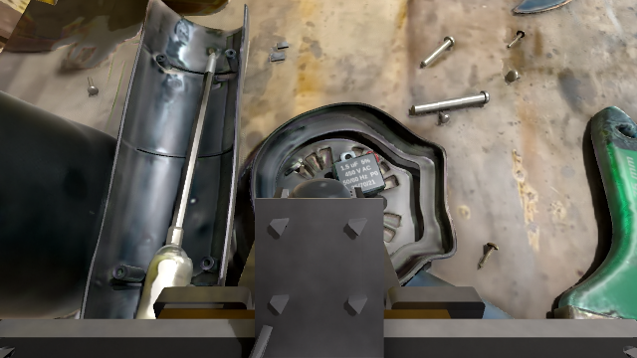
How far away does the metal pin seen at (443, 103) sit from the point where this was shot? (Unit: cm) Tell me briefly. 24.0cm or so.
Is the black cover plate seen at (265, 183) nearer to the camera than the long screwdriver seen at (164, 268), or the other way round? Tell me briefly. Closer: the long screwdriver
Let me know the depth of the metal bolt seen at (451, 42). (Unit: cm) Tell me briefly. 26.1cm or so.
